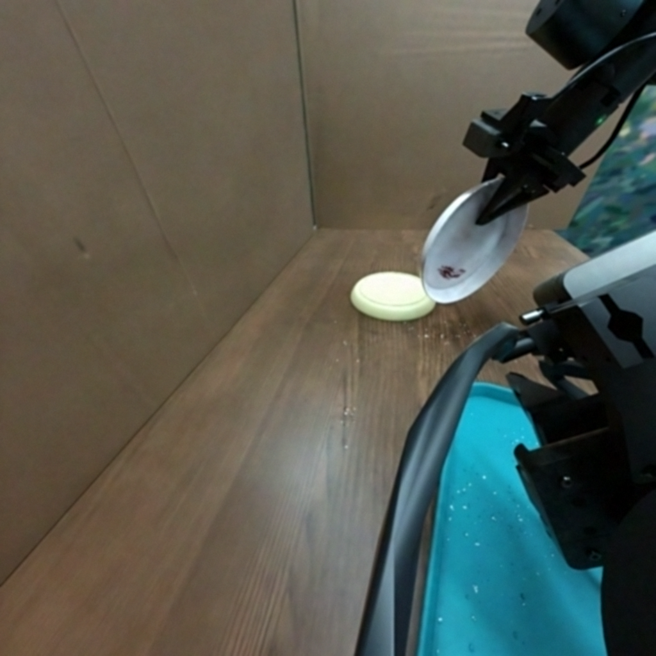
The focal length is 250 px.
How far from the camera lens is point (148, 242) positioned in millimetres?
312

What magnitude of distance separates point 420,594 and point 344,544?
2.65 inches

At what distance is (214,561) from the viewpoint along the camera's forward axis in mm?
221

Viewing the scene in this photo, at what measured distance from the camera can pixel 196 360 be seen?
0.414 metres

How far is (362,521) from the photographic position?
0.776 feet

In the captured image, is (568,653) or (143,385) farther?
(143,385)

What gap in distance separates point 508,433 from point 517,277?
455 millimetres

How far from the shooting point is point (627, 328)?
6.8 centimetres

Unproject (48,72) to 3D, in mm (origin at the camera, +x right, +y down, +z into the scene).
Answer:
(-241, -220, 211)

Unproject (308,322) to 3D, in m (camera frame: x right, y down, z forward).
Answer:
(-0.039, -0.011, 0.497)

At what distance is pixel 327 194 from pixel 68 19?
75.1 cm

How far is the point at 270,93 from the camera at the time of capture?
54.9 centimetres

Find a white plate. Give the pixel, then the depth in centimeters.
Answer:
[444, 275], 40.0 centimeters

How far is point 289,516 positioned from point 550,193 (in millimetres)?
1086

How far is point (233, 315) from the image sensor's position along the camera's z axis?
500 mm

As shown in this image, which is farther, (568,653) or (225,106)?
(225,106)

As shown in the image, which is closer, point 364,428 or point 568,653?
point 568,653

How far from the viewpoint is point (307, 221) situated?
2.818ft
